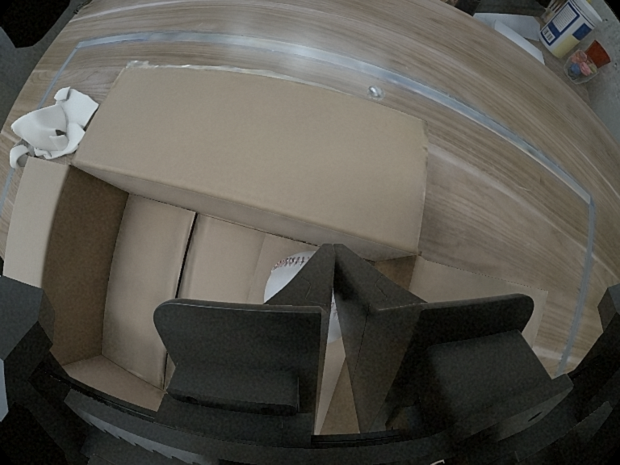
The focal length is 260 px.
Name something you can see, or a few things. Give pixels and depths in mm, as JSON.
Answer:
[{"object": "off-white cloth", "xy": [72, 110], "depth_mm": 255}]

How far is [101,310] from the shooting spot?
22.1 centimetres

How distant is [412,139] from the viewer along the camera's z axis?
16.0cm

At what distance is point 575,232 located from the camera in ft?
0.81

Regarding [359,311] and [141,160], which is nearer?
[359,311]

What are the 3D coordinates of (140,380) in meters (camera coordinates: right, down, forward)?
(-0.189, 0.165, 0.212)

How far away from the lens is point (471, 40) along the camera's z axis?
27.9cm

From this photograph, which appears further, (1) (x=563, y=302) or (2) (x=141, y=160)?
(1) (x=563, y=302)

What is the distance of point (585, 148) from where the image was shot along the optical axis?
0.26 metres

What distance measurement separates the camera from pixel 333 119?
159 mm

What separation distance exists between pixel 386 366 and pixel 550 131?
1.528 ft

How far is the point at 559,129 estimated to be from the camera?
26.4 centimetres

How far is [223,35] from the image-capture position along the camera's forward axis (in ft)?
0.90

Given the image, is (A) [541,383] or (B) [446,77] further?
(B) [446,77]

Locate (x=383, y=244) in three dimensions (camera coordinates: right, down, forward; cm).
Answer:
(4.2, 0.7, 14.3)

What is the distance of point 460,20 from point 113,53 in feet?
1.96

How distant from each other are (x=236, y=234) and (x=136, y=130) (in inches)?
5.21

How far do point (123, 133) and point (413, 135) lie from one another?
0.714 feet
